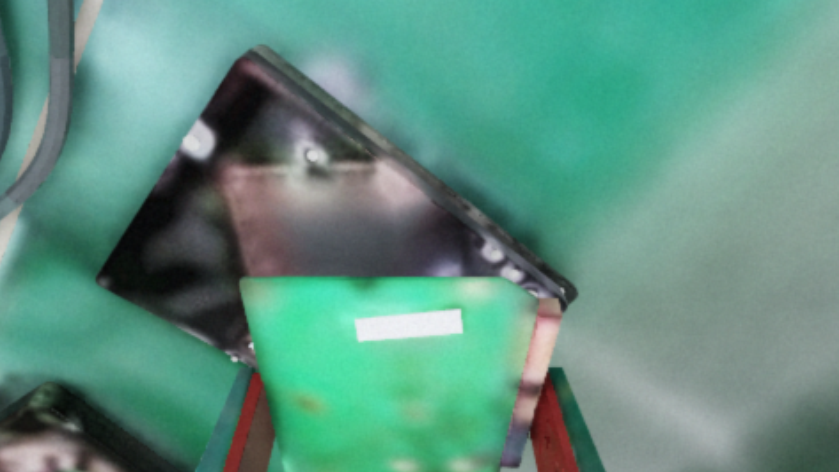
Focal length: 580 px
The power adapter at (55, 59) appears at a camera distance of 165 mm.
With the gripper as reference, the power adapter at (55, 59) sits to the left.
